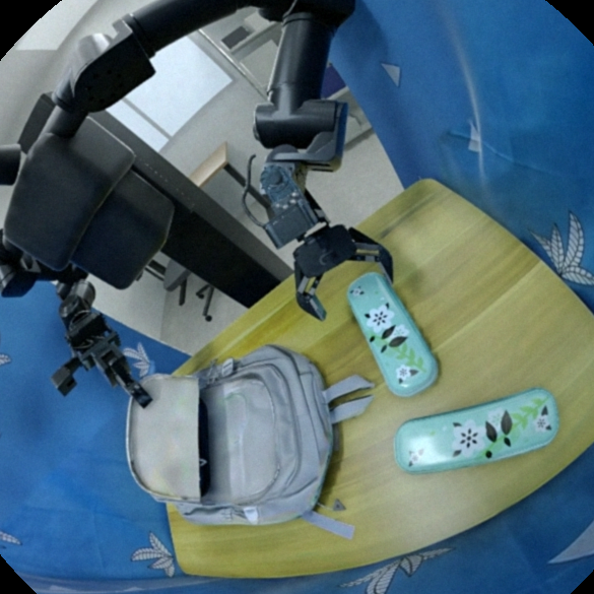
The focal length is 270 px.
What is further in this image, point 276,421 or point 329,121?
point 276,421

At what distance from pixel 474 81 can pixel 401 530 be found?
1.842ft

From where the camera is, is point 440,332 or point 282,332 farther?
point 282,332

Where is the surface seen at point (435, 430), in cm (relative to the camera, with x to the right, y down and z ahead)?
(17.0, 16.2, 27.3)

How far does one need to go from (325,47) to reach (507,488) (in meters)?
0.64

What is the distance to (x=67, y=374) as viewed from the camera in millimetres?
359

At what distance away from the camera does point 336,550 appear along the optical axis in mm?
277

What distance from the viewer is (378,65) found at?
1.143 ft

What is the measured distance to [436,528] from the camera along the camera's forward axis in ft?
0.74

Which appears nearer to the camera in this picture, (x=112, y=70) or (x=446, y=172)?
(x=112, y=70)

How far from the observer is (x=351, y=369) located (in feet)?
1.42

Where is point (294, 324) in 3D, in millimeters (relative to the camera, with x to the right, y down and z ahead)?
(-4, 57, 557)

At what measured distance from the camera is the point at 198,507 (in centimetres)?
40.3

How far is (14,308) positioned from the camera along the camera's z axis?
473 mm

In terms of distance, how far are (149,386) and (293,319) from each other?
324 mm

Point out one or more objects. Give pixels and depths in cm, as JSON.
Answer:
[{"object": "mint-green floral pencil case", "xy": [398, 335], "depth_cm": 36.6}, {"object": "grey backpack", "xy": [277, 462], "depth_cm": 37.6}]

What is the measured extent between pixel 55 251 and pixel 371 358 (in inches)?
22.60

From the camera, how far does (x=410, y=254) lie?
467 mm
